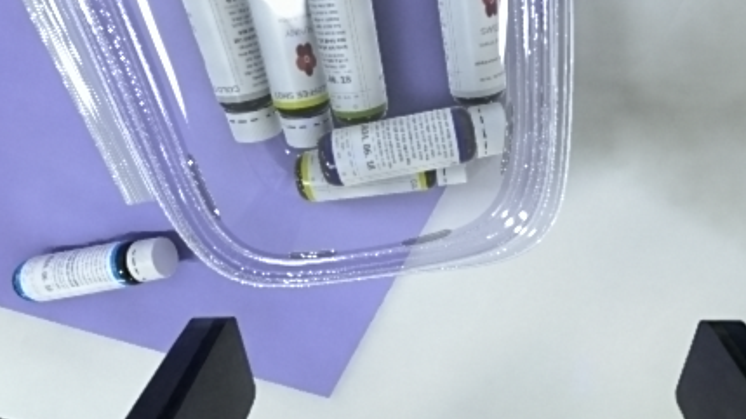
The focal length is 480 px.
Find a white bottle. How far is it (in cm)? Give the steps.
Location: (42, 272)
Opposite edges: (12, 283), (126, 263)
Size in the image = sqrt((126 - 12)**2 + (283 - 263)**2) = 116 px
Real size ~ 6.2 cm
Distance from the camera = focal length * real size / size in the image = 480 * 6.2 / 116 = 25.7 cm
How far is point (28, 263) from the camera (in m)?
0.25
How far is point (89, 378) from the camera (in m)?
0.32
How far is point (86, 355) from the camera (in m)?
0.31
